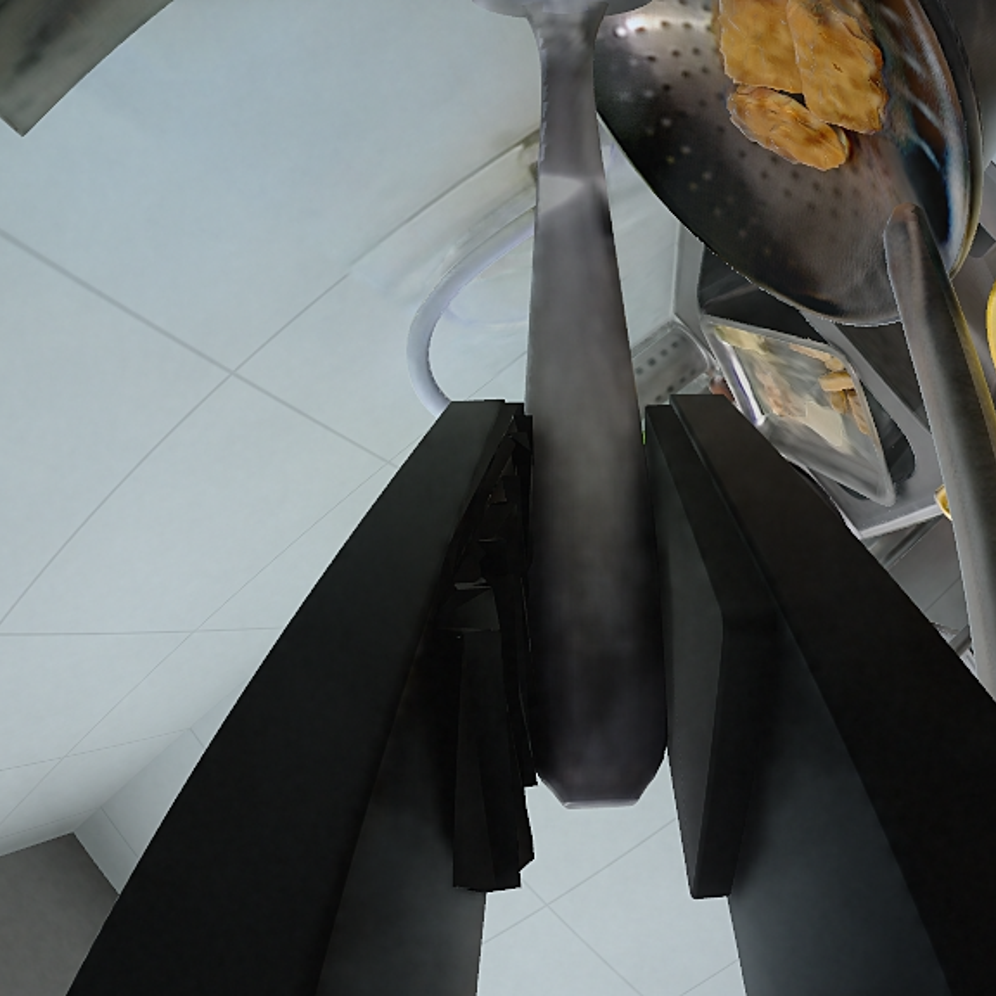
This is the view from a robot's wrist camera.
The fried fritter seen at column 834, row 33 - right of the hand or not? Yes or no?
Yes.
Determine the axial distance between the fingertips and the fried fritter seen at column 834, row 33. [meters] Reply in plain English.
0.224 m ahead.
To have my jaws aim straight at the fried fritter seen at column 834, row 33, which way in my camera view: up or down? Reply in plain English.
Move up in the image.
